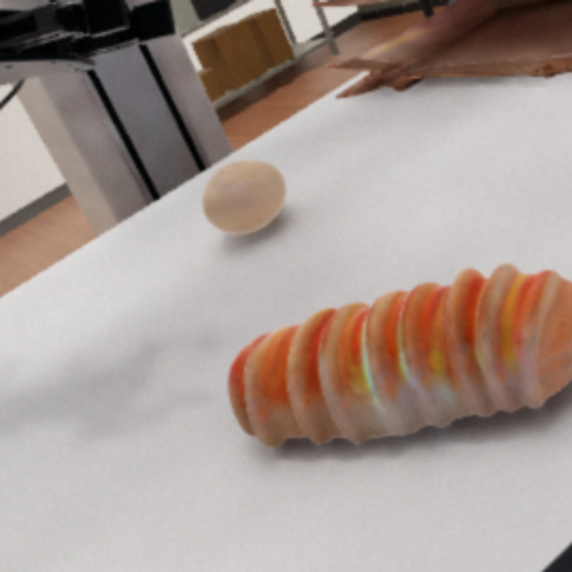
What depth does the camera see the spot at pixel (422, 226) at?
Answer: It's about 49.7 cm away.
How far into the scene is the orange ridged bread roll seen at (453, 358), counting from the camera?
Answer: About 30.4 cm from the camera.
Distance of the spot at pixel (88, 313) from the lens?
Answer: Maybe 60.5 cm.
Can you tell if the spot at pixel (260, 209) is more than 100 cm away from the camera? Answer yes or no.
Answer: No.
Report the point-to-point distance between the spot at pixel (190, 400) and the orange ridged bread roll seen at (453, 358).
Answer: Around 16.9 cm.
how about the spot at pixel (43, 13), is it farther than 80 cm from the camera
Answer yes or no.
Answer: No.
